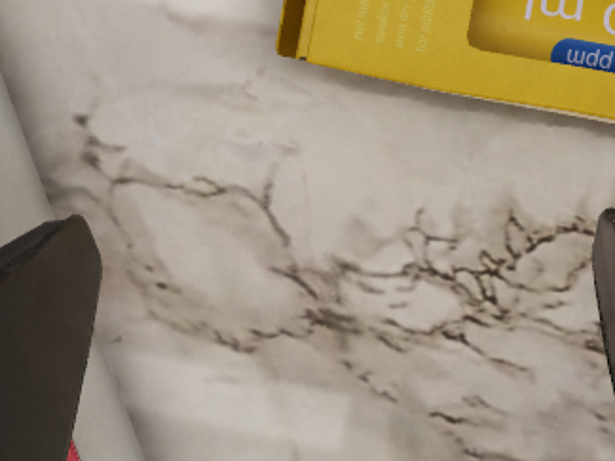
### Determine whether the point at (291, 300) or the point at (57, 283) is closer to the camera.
point at (57, 283)

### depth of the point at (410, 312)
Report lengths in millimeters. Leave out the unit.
282

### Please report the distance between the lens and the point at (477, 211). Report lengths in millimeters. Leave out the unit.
277

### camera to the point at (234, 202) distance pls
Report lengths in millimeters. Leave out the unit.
284

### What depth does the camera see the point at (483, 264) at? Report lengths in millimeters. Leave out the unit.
279

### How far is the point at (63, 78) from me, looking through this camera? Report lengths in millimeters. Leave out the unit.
285

